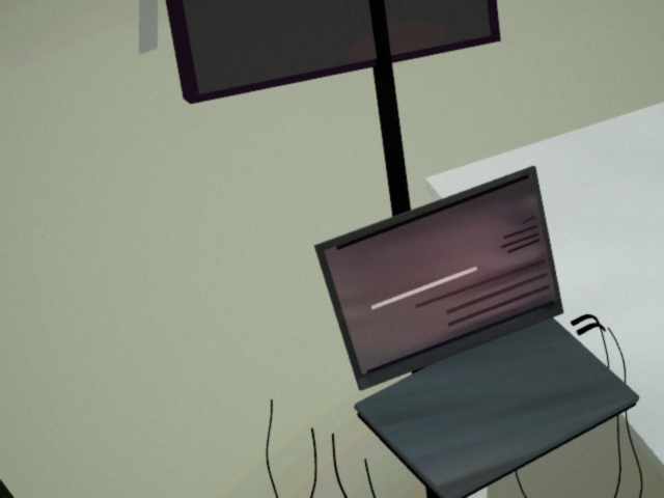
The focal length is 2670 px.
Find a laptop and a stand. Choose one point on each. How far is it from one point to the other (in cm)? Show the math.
Laptop: pixel (410, 305), depth ≈ 388.9 cm
Stand: pixel (399, 180), depth ≈ 385.1 cm
Offset in the image plane ≈ 18.2 cm
Depth offset = 388.9 - 385.1 = 3.8 cm
Distance = √(offset in the image plane² + depth offset²) = √(18.2² + 3.8²) = 18.6 cm
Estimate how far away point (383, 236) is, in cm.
383.8
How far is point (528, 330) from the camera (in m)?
3.973
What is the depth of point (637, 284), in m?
4.349
